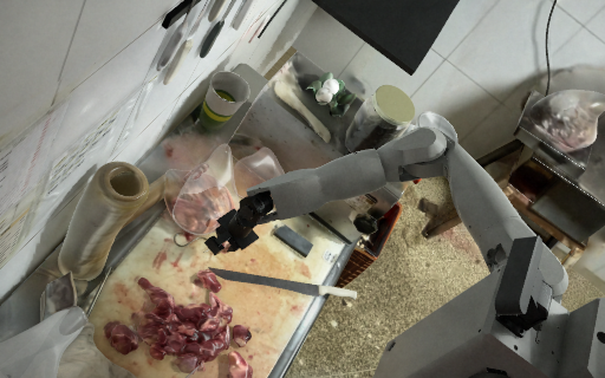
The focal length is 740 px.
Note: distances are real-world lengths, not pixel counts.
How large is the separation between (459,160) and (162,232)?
2.672 feet

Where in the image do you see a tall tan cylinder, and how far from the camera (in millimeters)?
[124, 199], 1575 millimeters

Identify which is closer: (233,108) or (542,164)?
(233,108)

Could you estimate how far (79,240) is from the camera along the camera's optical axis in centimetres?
169.5

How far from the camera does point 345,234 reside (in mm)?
2252

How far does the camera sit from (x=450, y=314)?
4.810ft

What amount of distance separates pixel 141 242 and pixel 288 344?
48.6 cm

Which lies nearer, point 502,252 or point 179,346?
point 502,252

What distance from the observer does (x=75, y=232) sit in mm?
1688

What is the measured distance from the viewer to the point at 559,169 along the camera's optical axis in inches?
125.05

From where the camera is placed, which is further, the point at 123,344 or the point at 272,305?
the point at 272,305

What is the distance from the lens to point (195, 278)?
1.98m

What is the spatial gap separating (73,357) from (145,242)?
38.0 cm

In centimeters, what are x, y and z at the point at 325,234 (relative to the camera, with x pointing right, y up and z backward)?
(7.0, -13.9, -226.7)

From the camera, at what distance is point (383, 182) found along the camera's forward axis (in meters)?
1.79

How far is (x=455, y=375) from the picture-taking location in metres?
1.38

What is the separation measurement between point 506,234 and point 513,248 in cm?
28.0

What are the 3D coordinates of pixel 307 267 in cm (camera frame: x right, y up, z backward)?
(1.6, -23.0, -217.1)
